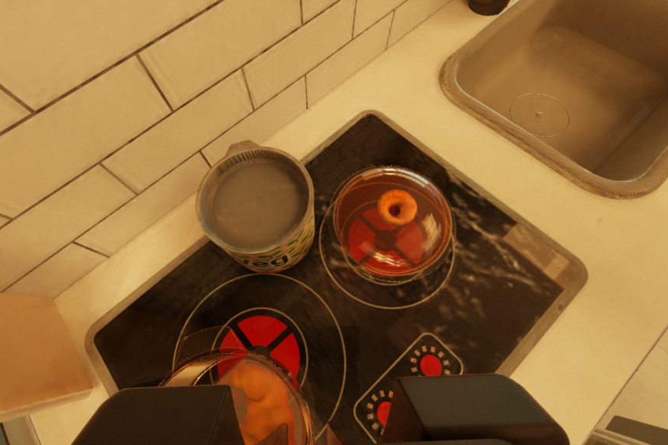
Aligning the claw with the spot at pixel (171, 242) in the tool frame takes 0.10 m to the left and 0.06 m up.
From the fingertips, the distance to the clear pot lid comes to 0.12 m.
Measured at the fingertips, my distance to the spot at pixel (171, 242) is 0.15 m.
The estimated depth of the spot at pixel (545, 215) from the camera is 0.20 m.
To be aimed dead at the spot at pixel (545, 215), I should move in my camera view up.
